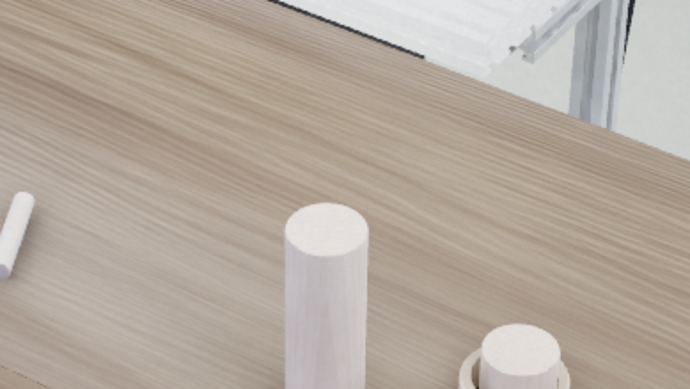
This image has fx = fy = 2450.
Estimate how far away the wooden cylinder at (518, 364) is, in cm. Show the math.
Actual size: about 2.9 cm
Endpoints: (480, 362), (558, 368)
Size in the image = sqrt((558 - 480)^2 + (368 - 362)^2) = 78 px
Depth = focal length * actual size / size in the image = 2450 * 2.9 / 78 = 91.1 cm
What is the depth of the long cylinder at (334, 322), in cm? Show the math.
Actual size: about 2.9 cm
Endpoints: (286, 322), (365, 322)
Size in the image = 365 - 286 = 79 px
Depth = focal length * actual size / size in the image = 2450 * 2.9 / 79 = 89.9 cm
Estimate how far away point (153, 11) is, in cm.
114.7
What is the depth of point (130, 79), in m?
1.103
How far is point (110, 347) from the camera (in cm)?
95.9
